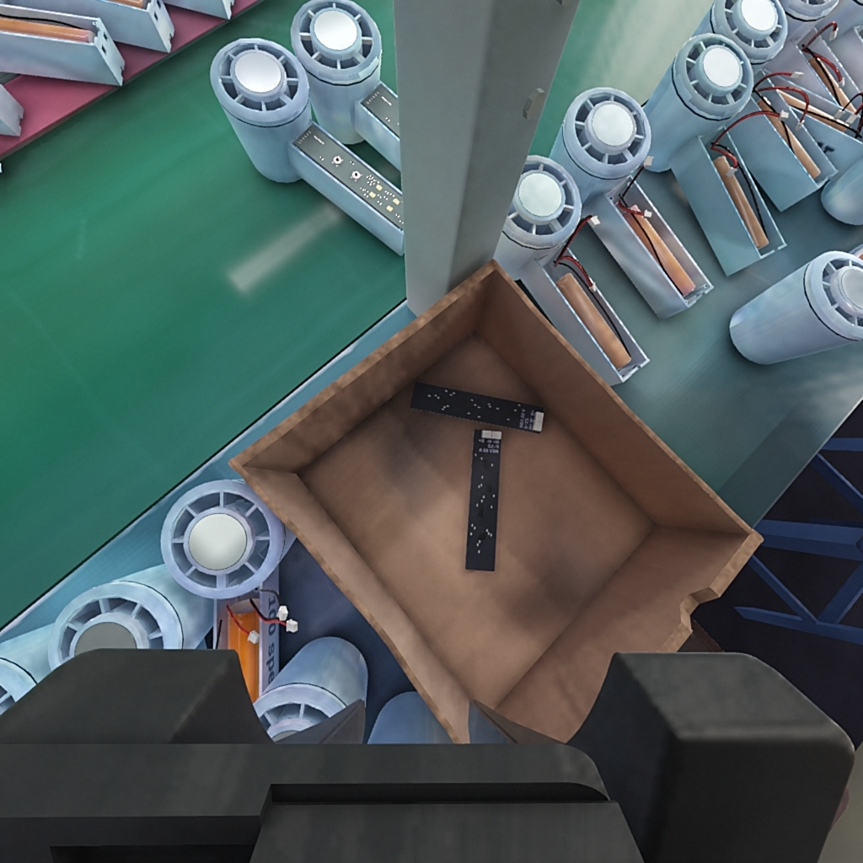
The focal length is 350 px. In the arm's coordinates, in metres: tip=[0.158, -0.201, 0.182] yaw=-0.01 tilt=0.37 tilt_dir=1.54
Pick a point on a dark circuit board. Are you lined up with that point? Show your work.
Dark circuit board: at (476, 548)
Where the gripper would land: (416, 616)
Gap right in the picture ≈ 0.039 m
Gap up in the picture ≈ 0.043 m
Picture right, in the arm's axes = (cos(yaw), sin(yaw)) = (cos(-0.01), sin(-0.01)) = (1.000, -0.010)
Picture up, in the arm's axes = (-sin(yaw), cos(yaw)) = (0.010, 1.000)
Move = gap right * picture right + gap up * picture up = 0.039 * (1.000, -0.010) + 0.043 * (0.010, 1.000) = (0.039, 0.043) m
New position = tip + move = (0.158, -0.201) + (0.039, 0.043) = (0.197, -0.158) m
Length of the move = sqrt(0.039^2 + 0.043^2) = 0.058 m
Lined up (within 0.02 m)? 0.058 >= 0.02, so no
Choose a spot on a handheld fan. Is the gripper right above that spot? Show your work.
Handheld fan: at (263, 83)
Where the gripper would land: (416, 616)
Gap right in the picture ≈ -0.106 m
Gap up in the picture ≈ 0.331 m
Picture right, in the arm's axes = (cos(yaw), sin(yaw)) = (cos(-0.01), sin(-0.01)) = (1.000, -0.010)
Picture up, in the arm's axes = (-sin(yaw), cos(yaw)) = (0.010, 1.000)
Move = gap right * picture right + gap up * picture up = -0.106 * (1.000, -0.010) + 0.331 * (0.010, 1.000) = (-0.103, 0.332) m
New position = tip + move = (0.158, -0.201) + (-0.103, 0.332) = (0.055, 0.131) m
Length of the move = sqrt((-0.103)^2 + 0.332^2) = 0.348 m
Lined up (within 0.02 m)? 0.348 >= 0.02, so no
